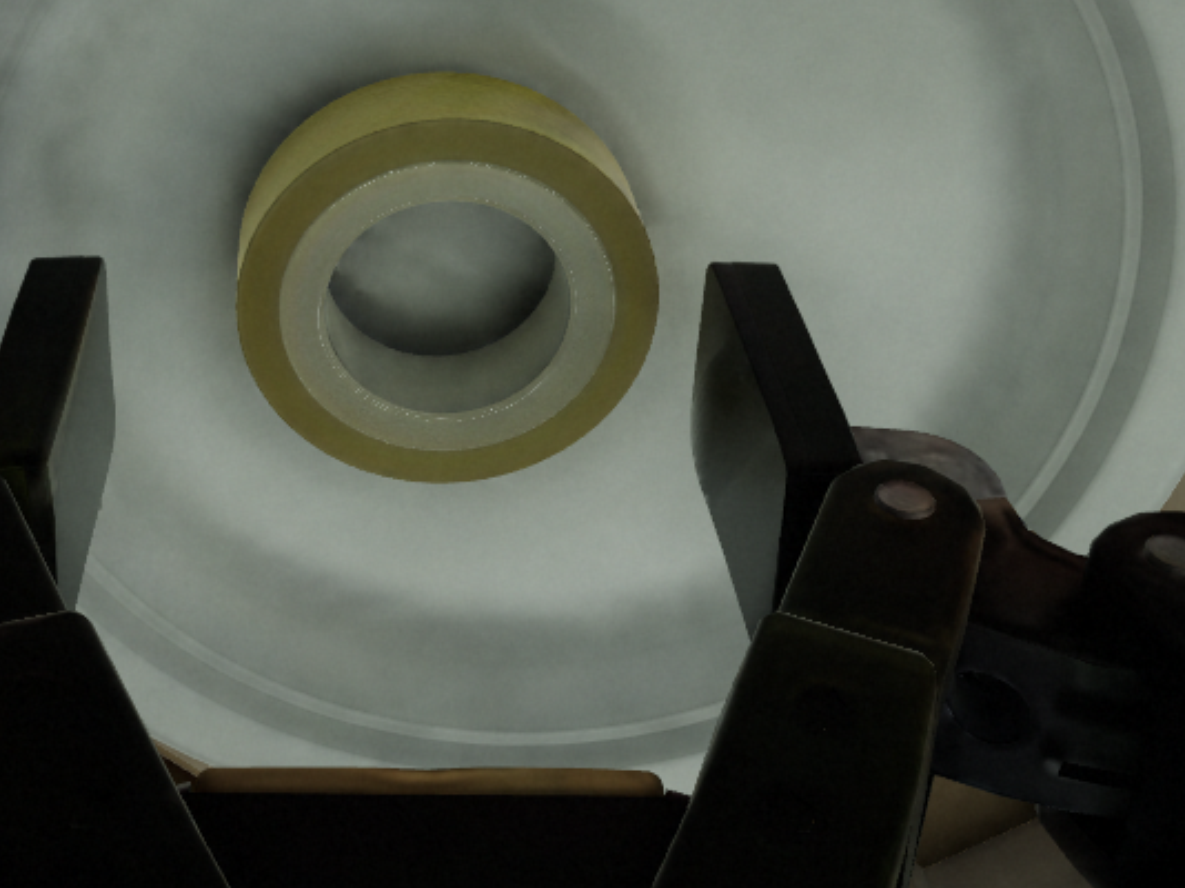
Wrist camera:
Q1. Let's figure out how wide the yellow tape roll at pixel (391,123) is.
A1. 1.8 inches

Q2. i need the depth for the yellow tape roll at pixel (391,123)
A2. 7.1 inches

